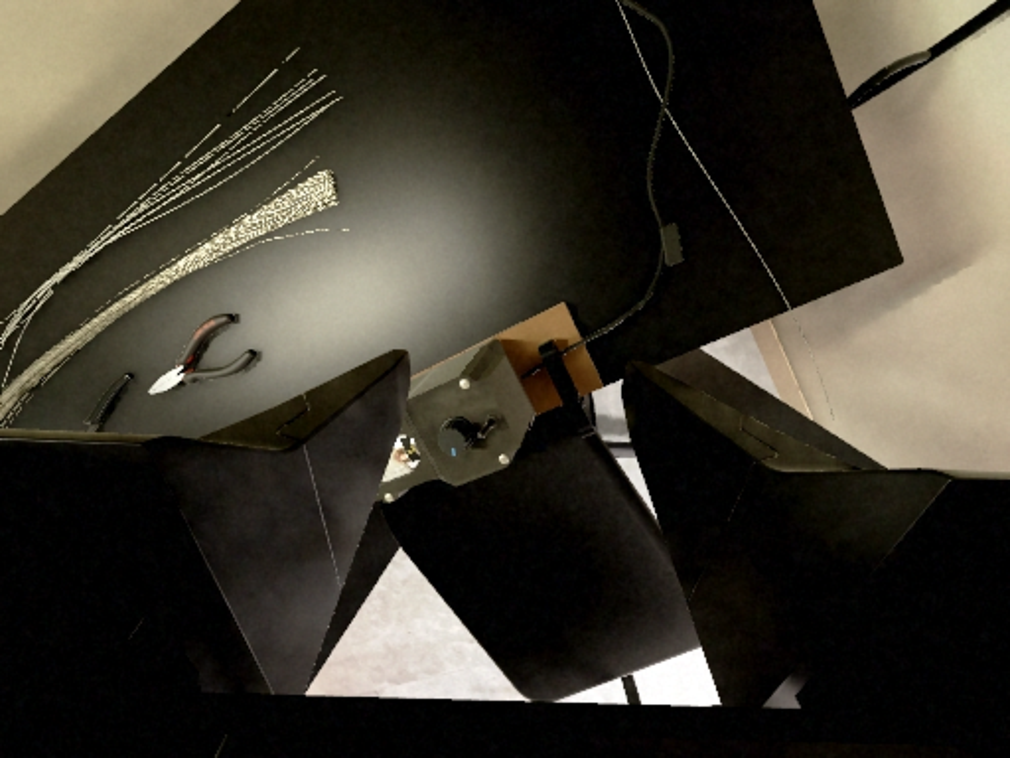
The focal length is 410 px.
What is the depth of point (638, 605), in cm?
77.3
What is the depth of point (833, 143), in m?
0.270
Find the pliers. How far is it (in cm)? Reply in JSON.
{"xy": [200, 334], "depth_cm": 38.0}
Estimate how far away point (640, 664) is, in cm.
80.7
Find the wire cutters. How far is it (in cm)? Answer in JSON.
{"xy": [117, 387], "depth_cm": 41.7}
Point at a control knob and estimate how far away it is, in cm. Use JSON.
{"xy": [458, 439], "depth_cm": 23.7}
